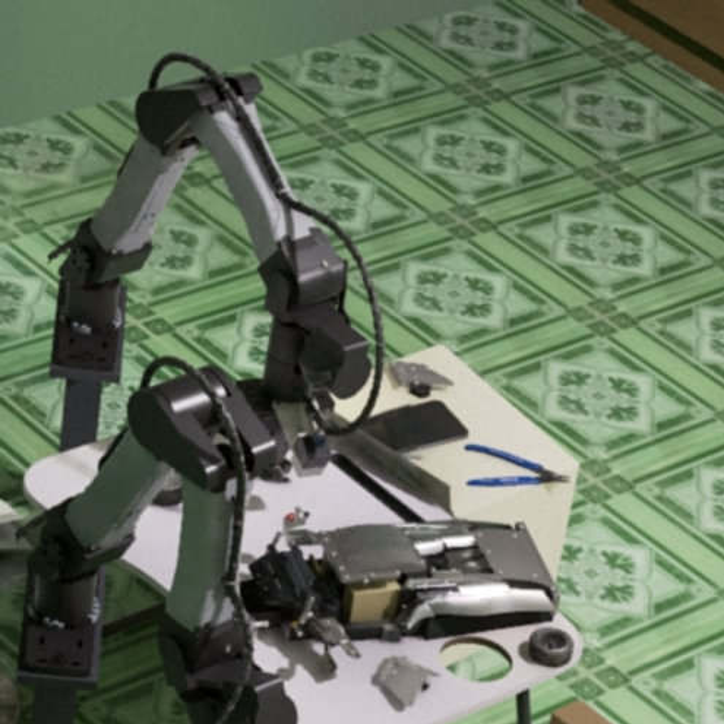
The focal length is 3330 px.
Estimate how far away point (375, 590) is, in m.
3.601
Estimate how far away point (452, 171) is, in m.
5.071
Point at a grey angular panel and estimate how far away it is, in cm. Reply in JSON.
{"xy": [411, 682], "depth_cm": 353.6}
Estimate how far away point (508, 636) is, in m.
3.650
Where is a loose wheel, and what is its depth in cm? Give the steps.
Pixel: (550, 639)
Edges: (528, 647), (572, 647)
Apparent span = 572 − 528 = 44 px
Real span ≈ 4.9 cm
Depth = focal length × real span ÷ apparent span = 3330 × 4.9 ÷ 44 = 370.8 cm
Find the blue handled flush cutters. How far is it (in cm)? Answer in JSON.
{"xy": [544, 473], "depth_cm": 397.4}
